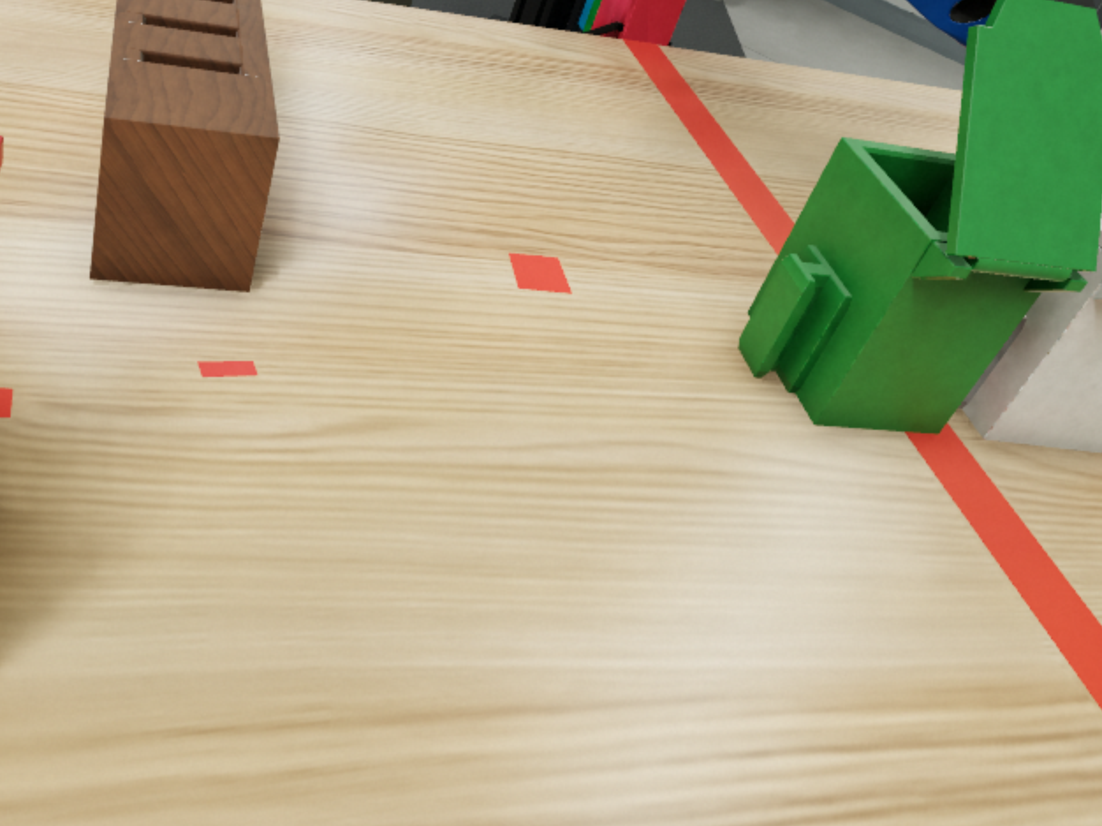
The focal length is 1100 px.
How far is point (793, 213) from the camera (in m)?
0.45
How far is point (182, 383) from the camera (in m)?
0.29
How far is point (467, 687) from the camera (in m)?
0.24
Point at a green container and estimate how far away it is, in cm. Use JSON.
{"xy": [1020, 210], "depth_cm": 29.4}
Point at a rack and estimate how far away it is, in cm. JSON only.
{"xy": [154, 152], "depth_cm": 29.3}
